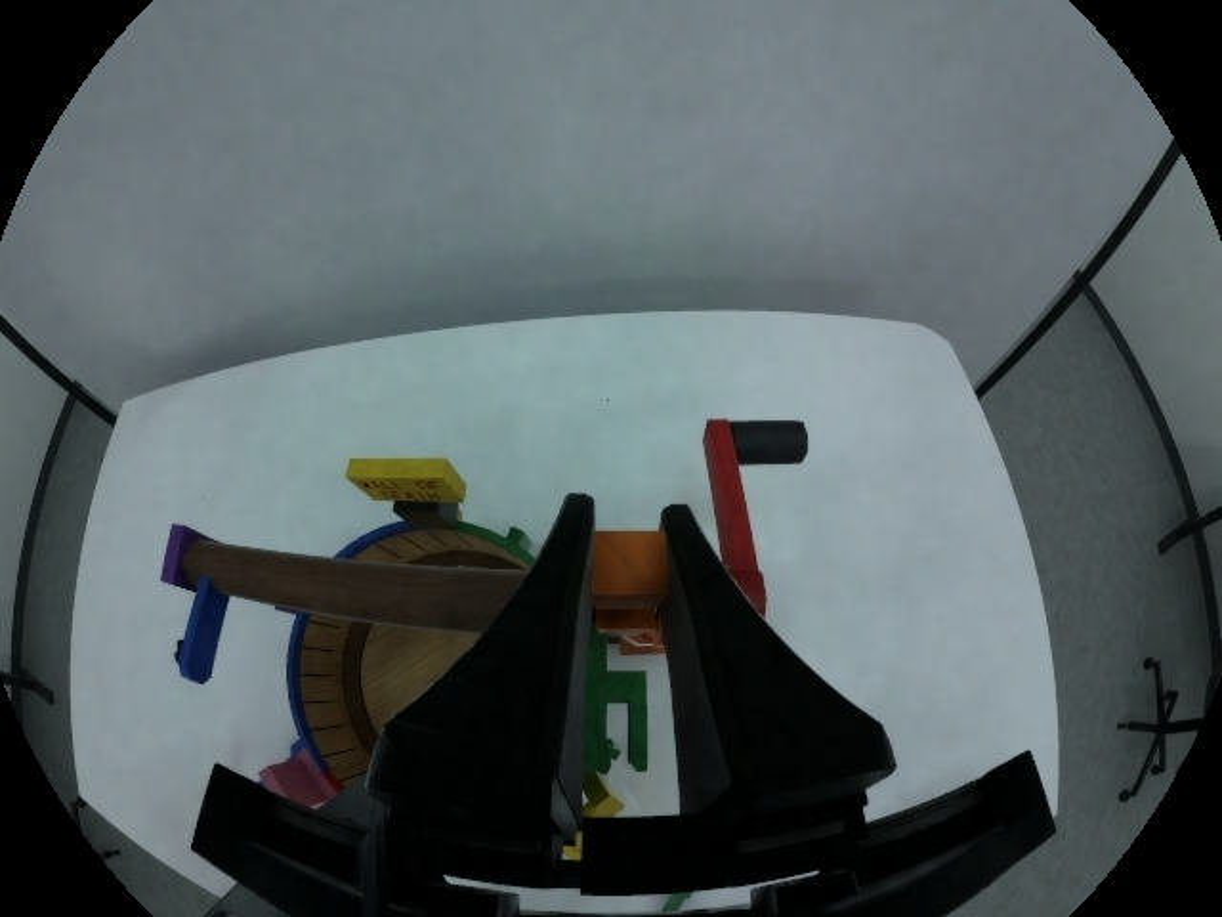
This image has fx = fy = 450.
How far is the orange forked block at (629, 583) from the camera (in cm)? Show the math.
Physical span ≈ 1.6 cm
Endpoints: (591, 583), (667, 583)
Span in the image = 667 − 591 = 76 px
Distance = focal length × physical span ÷ span in the image = 450 × 1.6 ÷ 76 = 9.5 cm
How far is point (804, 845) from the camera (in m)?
0.04
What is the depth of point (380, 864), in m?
0.03
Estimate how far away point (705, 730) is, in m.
0.05
